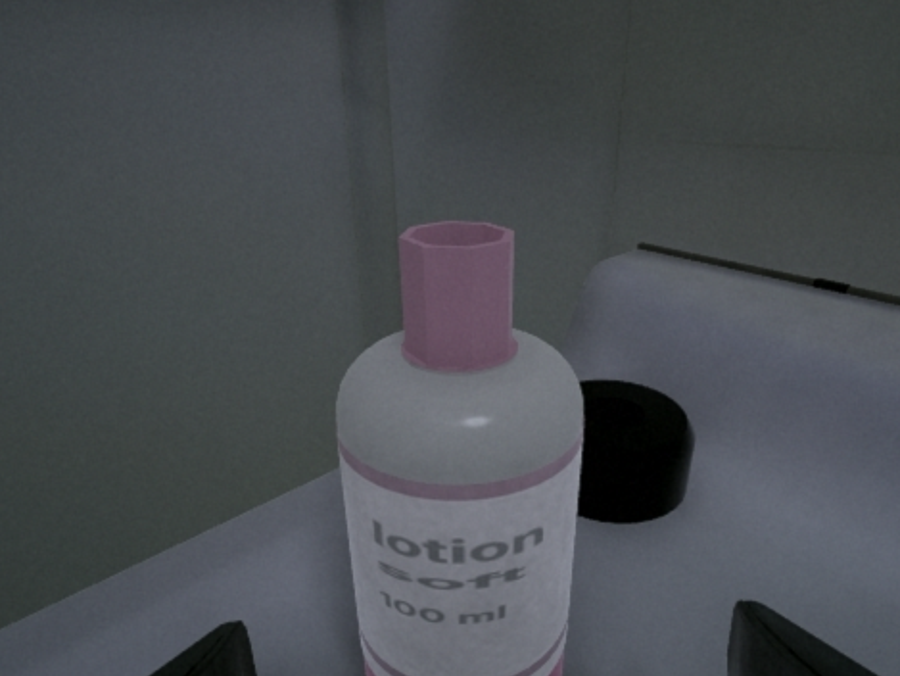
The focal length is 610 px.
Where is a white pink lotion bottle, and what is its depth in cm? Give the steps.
Position in the image: (430, 536)
Edges: (343, 490), (577, 490)
Span in pixels = 577 - 343 = 234 px
Real span ~ 3.9 cm
Distance = focal length * real span / span in pixels = 610 * 3.9 / 234 = 10.2 cm
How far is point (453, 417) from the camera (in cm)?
9.0
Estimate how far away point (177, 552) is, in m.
0.16
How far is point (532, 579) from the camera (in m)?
0.10
